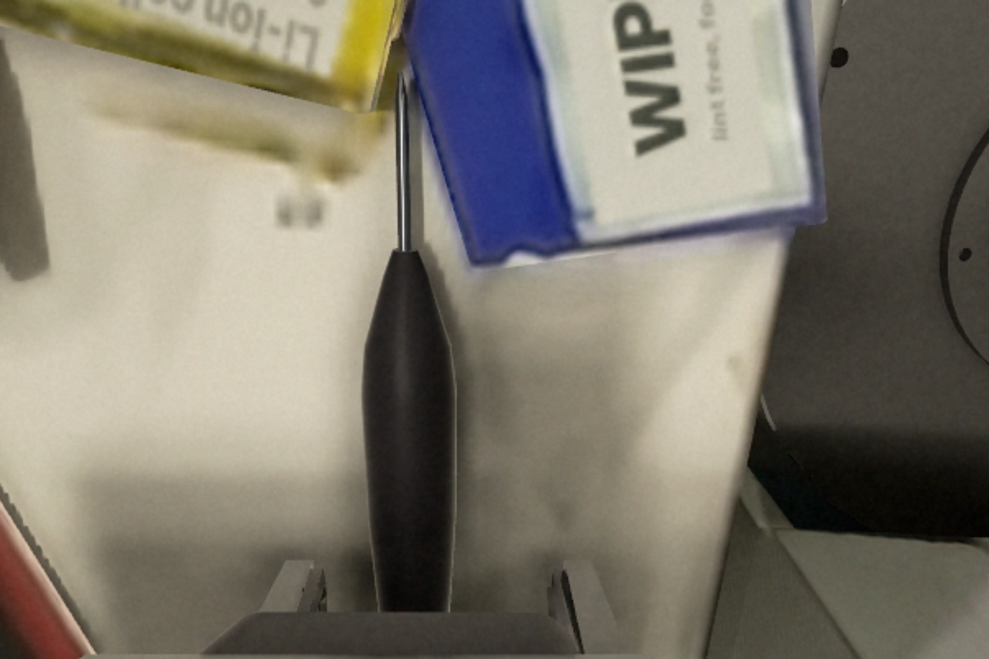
how far do my fingers have to go to hit the surface at <43, 572>, each way
Report lengths in inches. Roughly is fine.
left 3 inches, up 0 inches, forward 0 inches

lateral/vertical alignment correction for the surface at <33, 582>
Report lengths in inches. Roughly is fine.
left 3 inches, up 0 inches

Estimate the camera's range to the surface at <33, 582>. Report lengths in inches. Roughly is fine.
about 5 inches

